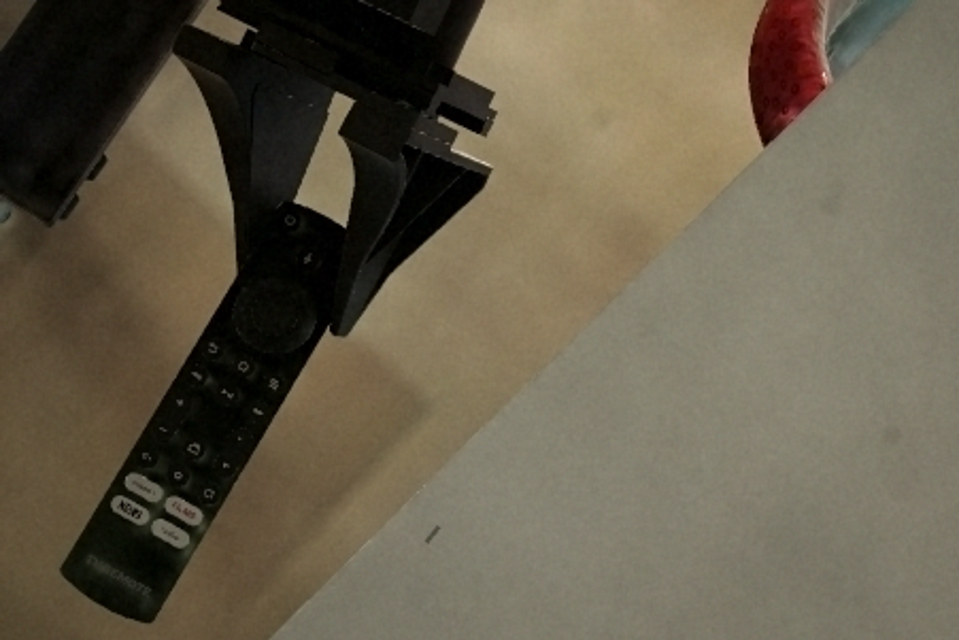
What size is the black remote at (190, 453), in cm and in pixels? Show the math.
Physical size ≈ 15.8 cm
Edge pixels: (100, 605), (331, 219)
Size in the image = √((331 − 100)² + (605 − 219)²) = 450 px
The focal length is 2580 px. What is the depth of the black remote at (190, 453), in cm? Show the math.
Distance from the camera = focal length × physical size ÷ size in the image = 2580 × 15.8 ÷ 450 = 90.6 cm
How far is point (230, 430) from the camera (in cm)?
89.5
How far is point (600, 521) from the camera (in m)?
0.813
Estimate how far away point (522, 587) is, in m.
0.807
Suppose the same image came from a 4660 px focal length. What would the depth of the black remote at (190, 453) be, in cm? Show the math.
Distance from the camera = focal length × physical size ÷ size in the image = 4660 × 15.8 ÷ 450 = 163.6 cm
